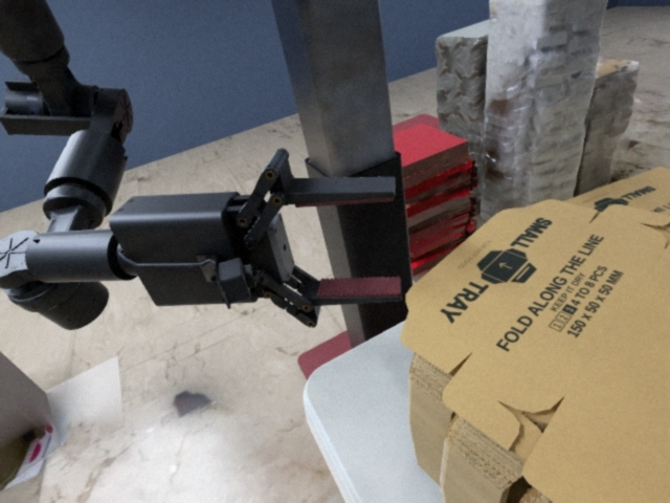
The surface at column 366, row 395 is at a depth of 0.395 metres.
Measured from the camera, the surface at column 342, row 234 is 0.804 metres away.
From where the picture was taken, the surface at column 229, row 440 is about 1.190 metres away.
Seen from the camera, the surface at column 64, row 286 lies at a depth of 0.381 metres.
